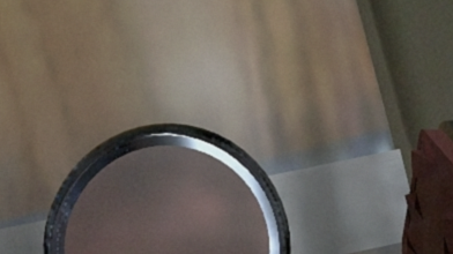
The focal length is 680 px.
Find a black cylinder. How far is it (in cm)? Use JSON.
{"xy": [203, 237], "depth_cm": 5.0}
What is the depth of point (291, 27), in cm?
13.1
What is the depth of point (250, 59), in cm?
13.0
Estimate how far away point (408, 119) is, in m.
1.029
